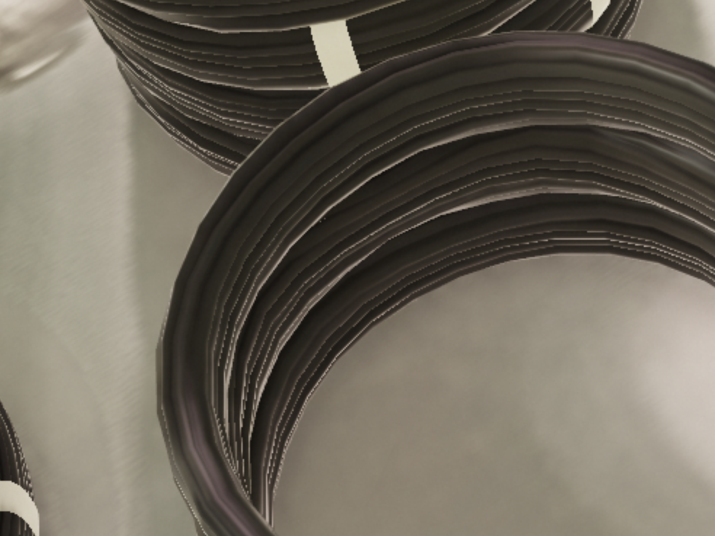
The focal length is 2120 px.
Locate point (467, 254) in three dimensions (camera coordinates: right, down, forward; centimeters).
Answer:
(4.5, -0.5, 86.4)

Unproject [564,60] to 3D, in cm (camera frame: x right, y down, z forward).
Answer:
(7.5, -7.6, 77.3)

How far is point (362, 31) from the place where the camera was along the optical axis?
811 mm

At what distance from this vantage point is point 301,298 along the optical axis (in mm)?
822

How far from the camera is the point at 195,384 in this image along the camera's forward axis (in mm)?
726

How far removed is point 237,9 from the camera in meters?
0.793

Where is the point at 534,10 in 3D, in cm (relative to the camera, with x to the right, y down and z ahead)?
(7.0, -10.3, 84.7)

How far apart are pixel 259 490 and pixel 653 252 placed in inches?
7.30

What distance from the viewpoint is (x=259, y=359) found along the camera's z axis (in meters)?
0.804

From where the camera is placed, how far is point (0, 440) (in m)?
0.843

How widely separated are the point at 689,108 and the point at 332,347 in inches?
7.28

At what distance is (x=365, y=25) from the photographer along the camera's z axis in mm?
808

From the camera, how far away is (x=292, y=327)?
825mm

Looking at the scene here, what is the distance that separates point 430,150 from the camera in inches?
32.02
